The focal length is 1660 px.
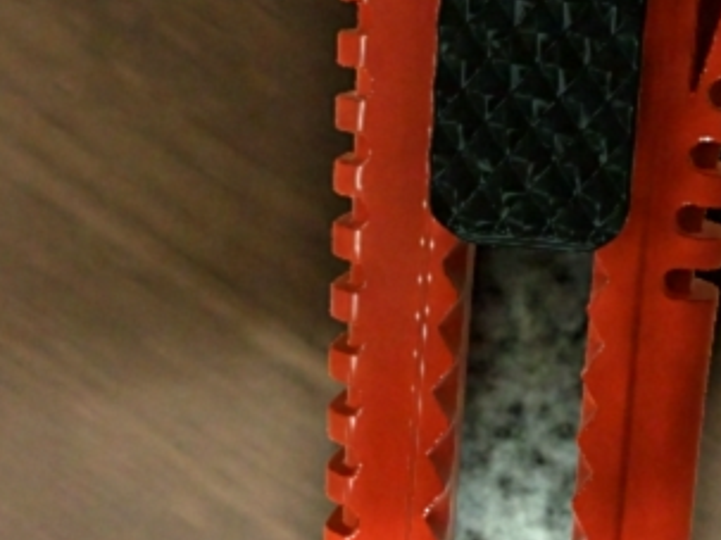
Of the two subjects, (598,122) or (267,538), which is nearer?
(598,122)

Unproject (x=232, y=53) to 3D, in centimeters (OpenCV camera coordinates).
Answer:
(-0.9, -1.5, 12.0)

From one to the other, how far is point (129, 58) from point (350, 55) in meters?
0.022

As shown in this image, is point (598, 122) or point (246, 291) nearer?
point (598, 122)

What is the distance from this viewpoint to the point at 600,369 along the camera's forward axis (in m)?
0.106

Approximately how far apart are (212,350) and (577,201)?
3.4 cm

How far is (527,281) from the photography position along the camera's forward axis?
4.39 inches

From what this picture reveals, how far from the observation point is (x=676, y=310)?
10.5cm

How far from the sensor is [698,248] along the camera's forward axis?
10.4 cm

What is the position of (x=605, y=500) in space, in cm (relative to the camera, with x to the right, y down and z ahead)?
(1.6, 1.5, 10.7)

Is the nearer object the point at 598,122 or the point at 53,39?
the point at 598,122

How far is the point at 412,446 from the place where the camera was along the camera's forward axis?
0.110 m

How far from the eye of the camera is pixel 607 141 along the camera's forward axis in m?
0.101

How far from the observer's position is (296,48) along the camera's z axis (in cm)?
11.9

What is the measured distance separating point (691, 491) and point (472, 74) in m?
0.031

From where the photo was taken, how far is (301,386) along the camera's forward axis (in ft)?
0.405

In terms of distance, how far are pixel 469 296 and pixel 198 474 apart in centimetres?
2.8

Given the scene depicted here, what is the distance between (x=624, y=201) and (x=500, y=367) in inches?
0.66

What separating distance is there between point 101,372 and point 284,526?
18 millimetres

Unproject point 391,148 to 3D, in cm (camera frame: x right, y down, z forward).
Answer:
(0.2, -0.8, 10.7)

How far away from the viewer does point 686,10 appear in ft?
0.332
